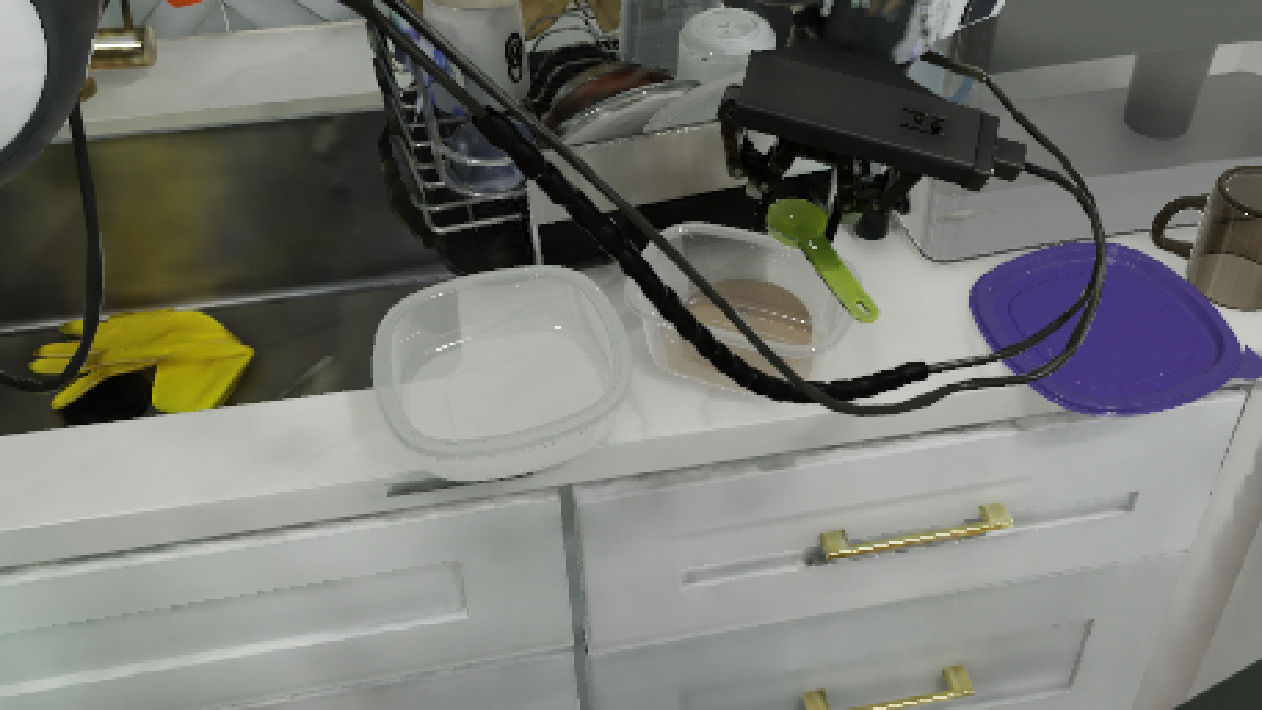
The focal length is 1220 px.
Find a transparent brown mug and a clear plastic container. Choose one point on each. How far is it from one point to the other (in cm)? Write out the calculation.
Transparent brown mug: pixel (1252, 241), depth ≈ 88.5 cm
Clear plastic container: pixel (457, 357), depth ≈ 89.4 cm
Difference across the image ≈ 58.6 cm
Depth difference = 89.4 - 88.5 = 0.9 cm
Total distance = sqrt(difference across the image^2 + depth difference^2) = sqrt(58.6^2 + 0.9^2) = 58.6 cm
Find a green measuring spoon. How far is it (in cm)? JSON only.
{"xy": [807, 233], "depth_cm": 83.5}
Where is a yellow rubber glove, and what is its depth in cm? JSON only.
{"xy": [205, 368], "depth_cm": 120.5}
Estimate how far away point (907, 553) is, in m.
0.97
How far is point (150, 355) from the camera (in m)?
1.22
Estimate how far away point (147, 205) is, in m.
1.22
